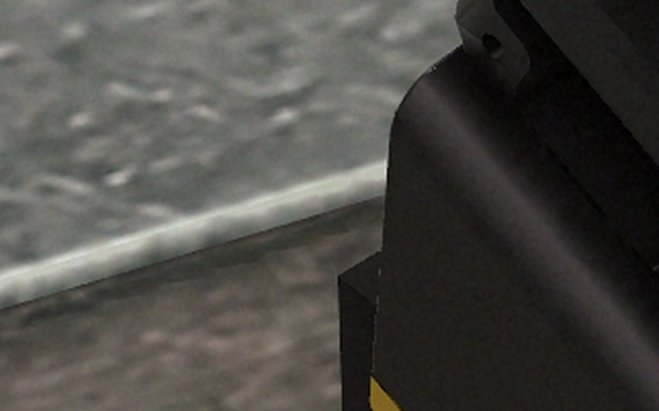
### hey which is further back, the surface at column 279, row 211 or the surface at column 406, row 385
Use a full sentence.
Ranking the surface at column 279, row 211 and the surface at column 406, row 385 by depth, the farther comes out as the surface at column 279, row 211.

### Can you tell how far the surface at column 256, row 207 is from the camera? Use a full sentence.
The camera sees the surface at column 256, row 207 at a depth of 57.0 centimeters.

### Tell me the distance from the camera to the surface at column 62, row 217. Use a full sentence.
Along the camera's viewing axis, the surface at column 62, row 217 is 56.9 centimeters out.

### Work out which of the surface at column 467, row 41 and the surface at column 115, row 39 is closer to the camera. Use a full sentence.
Checking the surface at column 467, row 41 against the surface at column 115, row 39, the one with less depth is the surface at column 467, row 41.

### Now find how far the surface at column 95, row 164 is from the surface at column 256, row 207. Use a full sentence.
The estimated distance from the surface at column 95, row 164 to the surface at column 256, row 207 is 1.7 centimeters.

